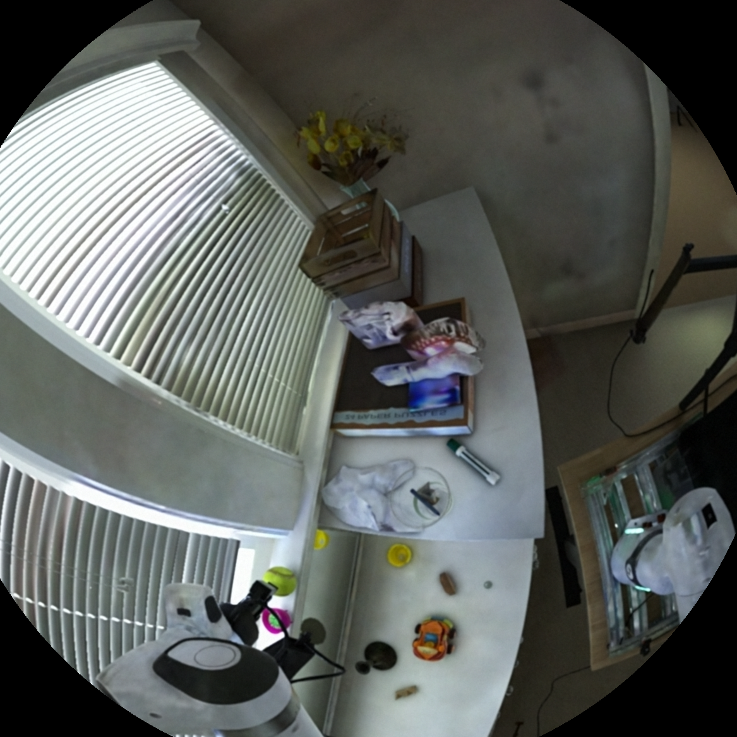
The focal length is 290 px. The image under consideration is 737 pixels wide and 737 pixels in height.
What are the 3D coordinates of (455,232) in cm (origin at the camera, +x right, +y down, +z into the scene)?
(27.3, -42.1, 79.9)

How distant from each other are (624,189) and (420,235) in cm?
95.3

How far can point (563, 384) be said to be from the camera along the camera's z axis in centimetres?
137.3

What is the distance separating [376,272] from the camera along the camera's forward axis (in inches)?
24.56

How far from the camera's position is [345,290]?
68.3cm

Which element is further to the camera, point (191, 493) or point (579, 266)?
point (579, 266)

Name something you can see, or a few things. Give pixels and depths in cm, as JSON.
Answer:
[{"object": "orange toy car", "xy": [437, 634], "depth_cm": 43.2}, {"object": "wooden crate", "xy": [376, 241], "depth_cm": 56.1}, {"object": "vase", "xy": [355, 174], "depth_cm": 82.0}]

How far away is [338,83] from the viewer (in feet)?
1.96

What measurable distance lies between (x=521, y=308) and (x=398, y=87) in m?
1.25

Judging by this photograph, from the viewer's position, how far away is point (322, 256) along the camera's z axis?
0.59m

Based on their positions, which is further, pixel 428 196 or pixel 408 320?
pixel 428 196

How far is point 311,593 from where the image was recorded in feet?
1.64

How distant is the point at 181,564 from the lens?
29.6cm

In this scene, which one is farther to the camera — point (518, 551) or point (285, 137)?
point (285, 137)

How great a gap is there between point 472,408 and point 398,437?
0.535 ft

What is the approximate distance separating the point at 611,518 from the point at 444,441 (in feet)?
1.68

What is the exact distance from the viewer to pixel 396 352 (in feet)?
2.03

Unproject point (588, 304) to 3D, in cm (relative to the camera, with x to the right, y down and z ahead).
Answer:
(126.5, -35.4, 127.7)
